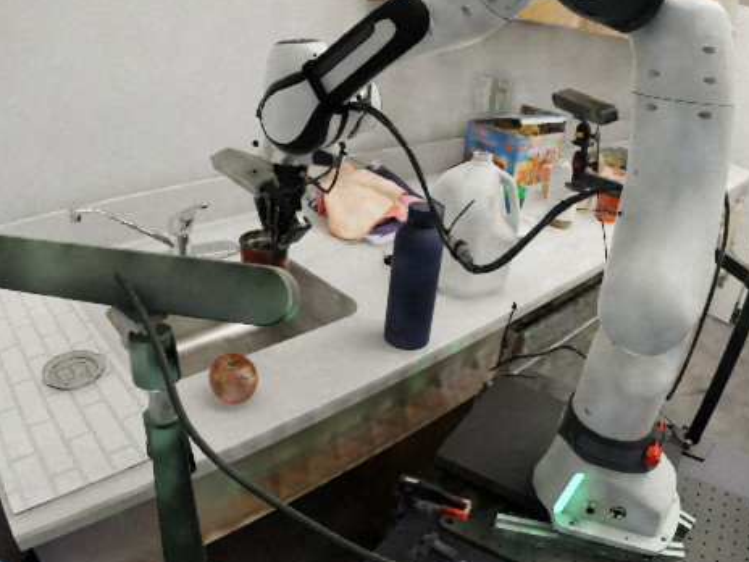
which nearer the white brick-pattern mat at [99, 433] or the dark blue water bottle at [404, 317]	the white brick-pattern mat
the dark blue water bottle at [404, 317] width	7 centimetres
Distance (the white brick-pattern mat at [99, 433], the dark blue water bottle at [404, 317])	45 centimetres
